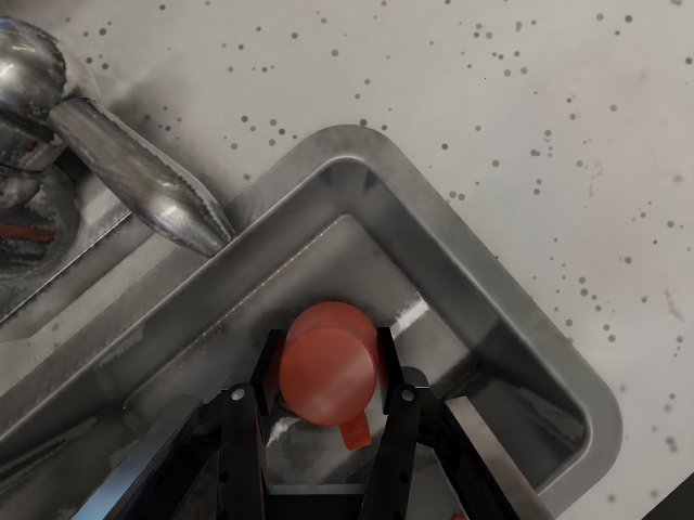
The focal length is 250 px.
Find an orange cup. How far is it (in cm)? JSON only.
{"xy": [338, 380], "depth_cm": 11.4}
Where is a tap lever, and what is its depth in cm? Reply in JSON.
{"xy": [178, 210], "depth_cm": 7.3}
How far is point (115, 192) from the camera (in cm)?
7.1
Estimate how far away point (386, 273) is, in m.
0.175
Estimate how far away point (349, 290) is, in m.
0.175
